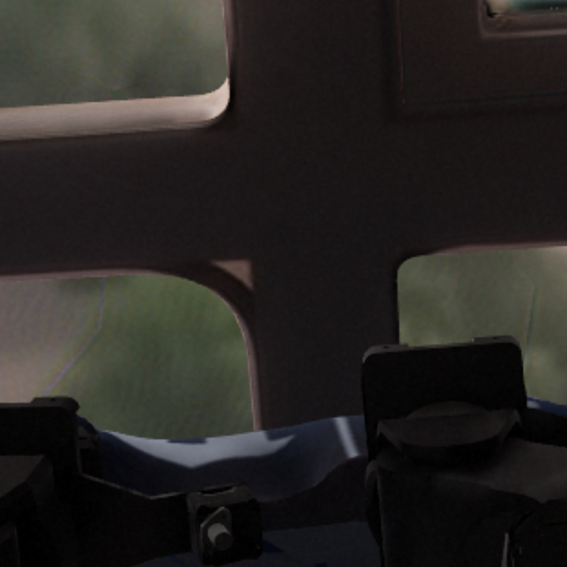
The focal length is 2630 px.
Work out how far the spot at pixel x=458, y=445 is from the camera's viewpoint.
Somewhere near 979mm.
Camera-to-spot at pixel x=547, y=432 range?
1076mm from the camera.
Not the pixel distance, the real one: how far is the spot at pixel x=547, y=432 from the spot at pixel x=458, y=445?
Estimated: 106mm.
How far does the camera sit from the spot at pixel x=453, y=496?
963mm, roughly.
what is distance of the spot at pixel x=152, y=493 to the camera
Its depth is about 1167mm.
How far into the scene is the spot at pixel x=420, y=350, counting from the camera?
Somewhere near 1074mm.
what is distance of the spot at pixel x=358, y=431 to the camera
Estimated at 1181mm.
